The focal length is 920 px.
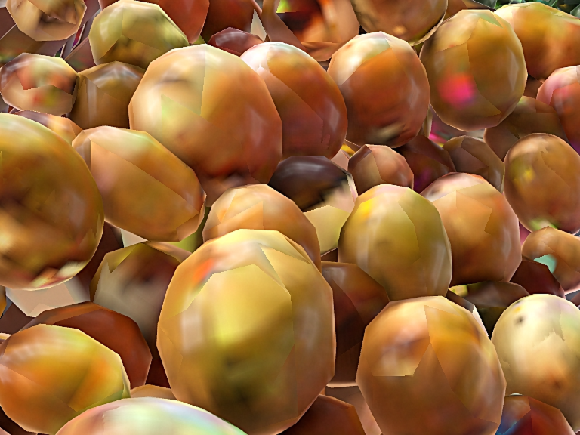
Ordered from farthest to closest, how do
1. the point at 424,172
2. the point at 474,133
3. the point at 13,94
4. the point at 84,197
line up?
the point at 474,133
the point at 424,172
the point at 13,94
the point at 84,197

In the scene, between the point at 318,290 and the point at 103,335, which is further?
the point at 103,335

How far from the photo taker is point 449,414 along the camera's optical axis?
0.276 m

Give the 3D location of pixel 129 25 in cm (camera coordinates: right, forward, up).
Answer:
(-6.2, 35.5, 7.4)

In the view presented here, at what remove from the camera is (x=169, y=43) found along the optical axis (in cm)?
36.3

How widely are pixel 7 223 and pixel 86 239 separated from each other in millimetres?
26

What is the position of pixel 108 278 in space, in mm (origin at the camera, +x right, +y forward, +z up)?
(-59, 299, -20)

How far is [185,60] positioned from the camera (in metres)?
0.318

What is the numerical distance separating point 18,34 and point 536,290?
0.256 meters

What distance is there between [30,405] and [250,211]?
0.100 m

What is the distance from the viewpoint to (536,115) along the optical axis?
17.69 inches

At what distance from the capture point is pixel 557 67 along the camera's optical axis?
48.8 centimetres

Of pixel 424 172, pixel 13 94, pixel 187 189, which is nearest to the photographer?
pixel 187 189

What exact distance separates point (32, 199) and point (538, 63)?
1.022 feet

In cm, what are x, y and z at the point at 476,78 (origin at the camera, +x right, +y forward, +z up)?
(8.5, 41.9, 6.3)

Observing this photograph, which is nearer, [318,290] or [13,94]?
[318,290]

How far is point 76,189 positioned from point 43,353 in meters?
0.059

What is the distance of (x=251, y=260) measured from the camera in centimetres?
25.3

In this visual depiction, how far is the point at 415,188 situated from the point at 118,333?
6.36 inches

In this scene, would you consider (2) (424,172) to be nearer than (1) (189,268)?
No

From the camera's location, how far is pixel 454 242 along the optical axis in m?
0.363

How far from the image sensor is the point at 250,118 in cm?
31.9

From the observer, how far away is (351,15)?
426 mm
